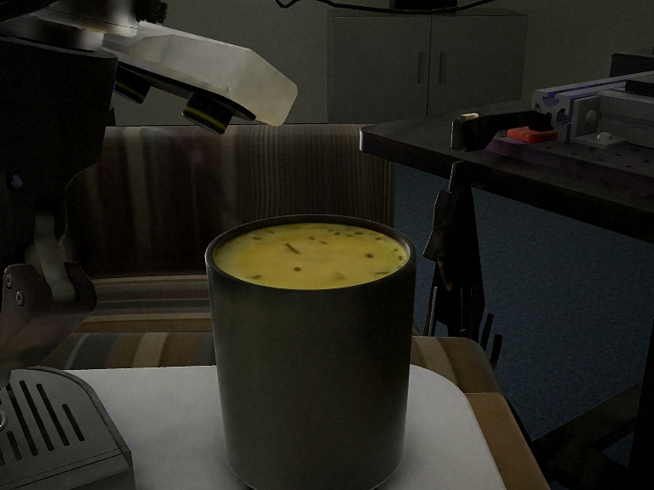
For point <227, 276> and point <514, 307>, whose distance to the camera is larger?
point <514, 307>

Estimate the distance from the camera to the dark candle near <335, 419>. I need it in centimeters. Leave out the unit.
30.8

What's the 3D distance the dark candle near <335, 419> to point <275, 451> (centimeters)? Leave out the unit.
3.0

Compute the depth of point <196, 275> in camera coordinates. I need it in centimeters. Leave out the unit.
115.9

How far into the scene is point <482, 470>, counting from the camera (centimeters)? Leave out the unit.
34.9

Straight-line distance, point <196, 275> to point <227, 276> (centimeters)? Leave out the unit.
87.6

